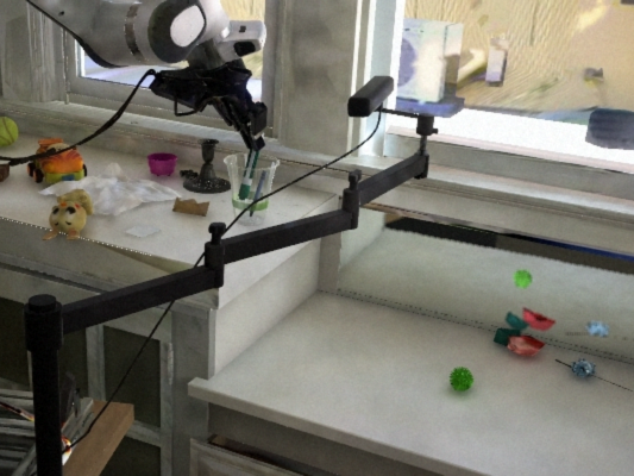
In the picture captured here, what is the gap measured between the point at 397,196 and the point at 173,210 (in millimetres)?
418

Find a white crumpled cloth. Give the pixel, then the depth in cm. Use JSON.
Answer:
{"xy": [113, 198], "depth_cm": 156.0}

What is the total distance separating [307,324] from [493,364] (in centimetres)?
34.6

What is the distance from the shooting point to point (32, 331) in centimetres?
88.3

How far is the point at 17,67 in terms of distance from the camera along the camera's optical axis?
1909 mm

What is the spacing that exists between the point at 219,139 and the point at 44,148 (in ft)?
1.110

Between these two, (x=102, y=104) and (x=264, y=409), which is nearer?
(x=264, y=409)

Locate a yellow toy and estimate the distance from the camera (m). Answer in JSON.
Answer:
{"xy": [60, 220], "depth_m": 1.382}

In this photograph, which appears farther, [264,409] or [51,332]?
[264,409]

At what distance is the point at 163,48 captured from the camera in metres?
1.206

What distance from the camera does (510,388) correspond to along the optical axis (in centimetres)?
144.7

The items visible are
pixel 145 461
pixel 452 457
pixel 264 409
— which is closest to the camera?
pixel 452 457

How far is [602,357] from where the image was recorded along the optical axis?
1.574 metres

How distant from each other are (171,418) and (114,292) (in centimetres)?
56.3

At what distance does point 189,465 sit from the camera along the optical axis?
4.703 feet

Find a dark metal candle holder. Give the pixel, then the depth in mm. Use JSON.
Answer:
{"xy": [209, 174], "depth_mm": 1652}

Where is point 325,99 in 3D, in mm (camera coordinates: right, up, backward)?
(16, 260, -1629)

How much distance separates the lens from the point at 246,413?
1.362 metres

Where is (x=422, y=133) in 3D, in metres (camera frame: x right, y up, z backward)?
(0.167, 0.164, -1.375)

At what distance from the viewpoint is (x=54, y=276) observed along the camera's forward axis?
1488 millimetres
